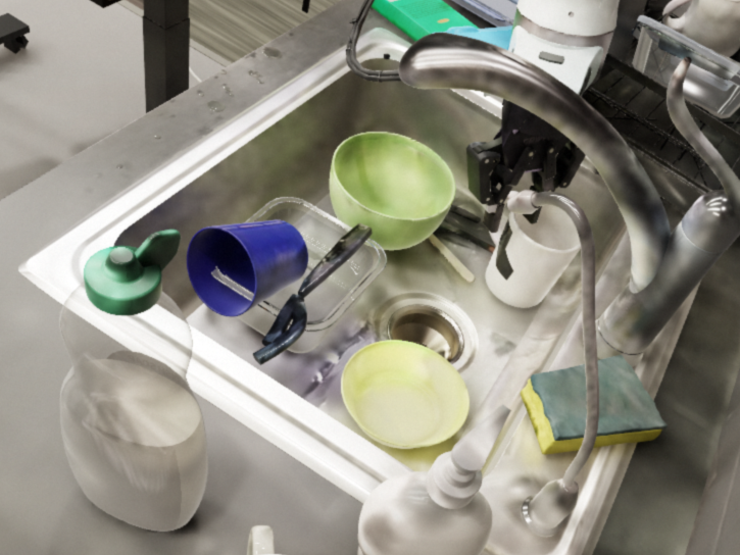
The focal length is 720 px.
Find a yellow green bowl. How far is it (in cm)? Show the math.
Pixel: (393, 390)
Edge pixels: (341, 394), (468, 394)
Size in the image = 468 - 341 = 127 px
Real size ≈ 12.5 cm
Distance from the camera = focal length × real size / size in the image = 720 × 12.5 / 127 = 70.9 cm
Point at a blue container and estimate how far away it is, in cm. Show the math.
Pixel: (281, 259)
Edge pixels: (188, 274), (308, 262)
Size in the image = √((308 - 188)² + (274 - 262)²) = 121 px
Real size ≈ 11.1 cm
Distance from the camera = focal length × real size / size in the image = 720 × 11.1 / 121 = 66.0 cm
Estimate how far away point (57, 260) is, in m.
0.560
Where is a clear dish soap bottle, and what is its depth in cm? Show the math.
Pixel: (130, 411)
Edge pixels: (60, 407), (198, 405)
Size in the image = √((198 - 60)² + (407 - 405)²) = 138 px
Real size ≈ 7.1 cm
Distance from the camera = focal length × real size / size in the image = 720 × 7.1 / 138 = 37.0 cm
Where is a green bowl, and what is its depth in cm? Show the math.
Pixel: (382, 169)
Edge pixels: (334, 151), (441, 222)
Size in the image = √((441 - 334)² + (222 - 151)²) = 128 px
Real size ≈ 14.5 cm
Distance from the camera = focal length × real size / size in the image = 720 × 14.5 / 128 = 81.6 cm
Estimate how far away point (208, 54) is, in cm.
217.6
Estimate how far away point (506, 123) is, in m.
0.687
